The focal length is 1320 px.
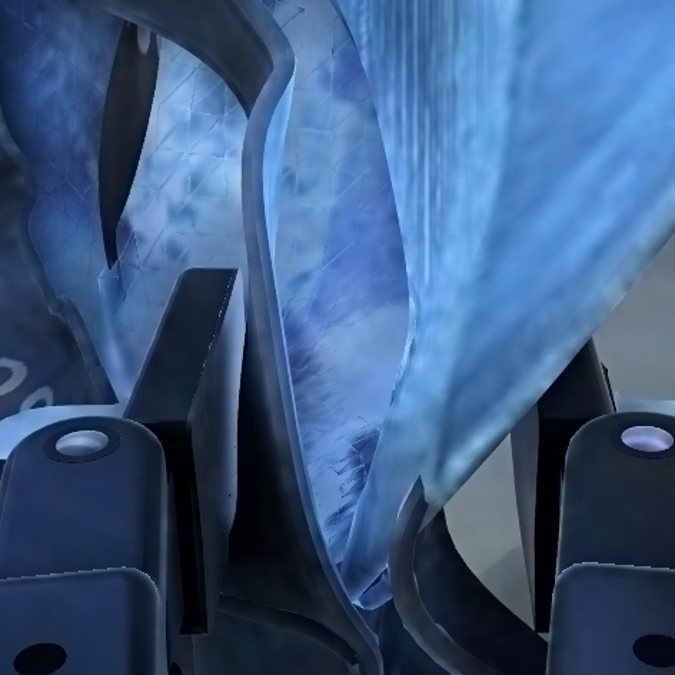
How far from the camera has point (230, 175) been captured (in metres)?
0.178

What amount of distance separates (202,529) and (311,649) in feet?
0.059

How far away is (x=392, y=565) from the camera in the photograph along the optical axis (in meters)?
0.109

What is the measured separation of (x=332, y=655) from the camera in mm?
121

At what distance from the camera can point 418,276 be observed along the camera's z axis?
12.2 cm

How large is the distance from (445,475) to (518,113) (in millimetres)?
33

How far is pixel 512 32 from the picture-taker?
119 millimetres

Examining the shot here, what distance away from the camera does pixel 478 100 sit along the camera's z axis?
12.1 cm

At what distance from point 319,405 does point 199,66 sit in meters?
0.050

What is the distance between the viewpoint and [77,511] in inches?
3.68

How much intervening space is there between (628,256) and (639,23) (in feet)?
0.068

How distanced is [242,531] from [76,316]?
0.150ft

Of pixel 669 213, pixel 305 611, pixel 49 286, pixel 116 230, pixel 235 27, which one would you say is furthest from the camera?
pixel 116 230

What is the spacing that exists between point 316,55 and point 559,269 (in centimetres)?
7.4

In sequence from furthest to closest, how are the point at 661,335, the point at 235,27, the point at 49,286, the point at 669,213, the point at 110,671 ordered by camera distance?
the point at 661,335 > the point at 49,286 > the point at 235,27 > the point at 669,213 > the point at 110,671

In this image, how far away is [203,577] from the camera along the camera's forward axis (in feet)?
0.380

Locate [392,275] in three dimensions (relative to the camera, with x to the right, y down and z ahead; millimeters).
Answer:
(7, -8, 176)

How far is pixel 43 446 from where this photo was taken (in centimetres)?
10.1

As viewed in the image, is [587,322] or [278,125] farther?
[278,125]

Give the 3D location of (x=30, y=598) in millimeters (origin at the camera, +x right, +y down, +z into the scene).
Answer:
(-18, 15, 78)

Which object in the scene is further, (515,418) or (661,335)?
(661,335)

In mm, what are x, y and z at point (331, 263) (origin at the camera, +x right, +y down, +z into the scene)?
(-1, -10, 179)

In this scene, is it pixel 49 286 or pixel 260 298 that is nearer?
pixel 260 298
